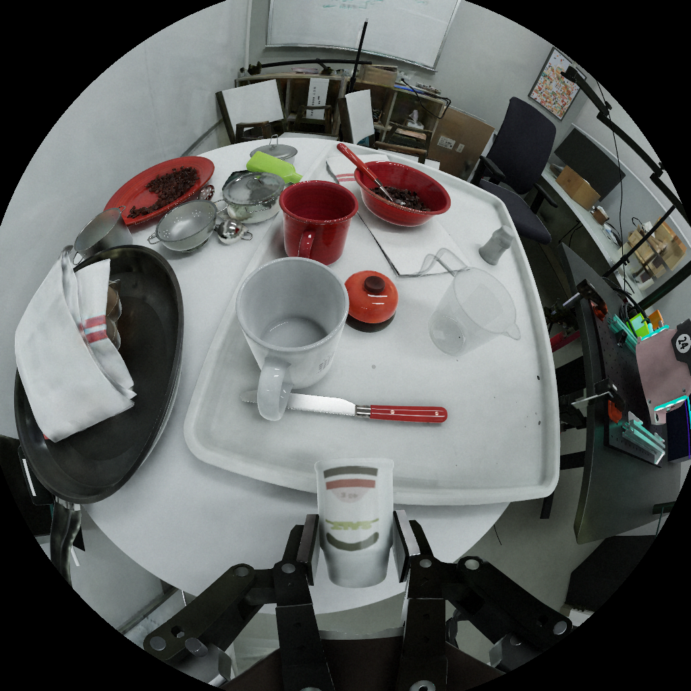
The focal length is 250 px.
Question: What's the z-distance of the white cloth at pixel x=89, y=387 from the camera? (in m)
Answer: 0.158 m

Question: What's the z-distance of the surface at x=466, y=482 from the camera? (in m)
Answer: 0.227 m

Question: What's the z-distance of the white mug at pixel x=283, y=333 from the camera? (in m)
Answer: 0.258 m

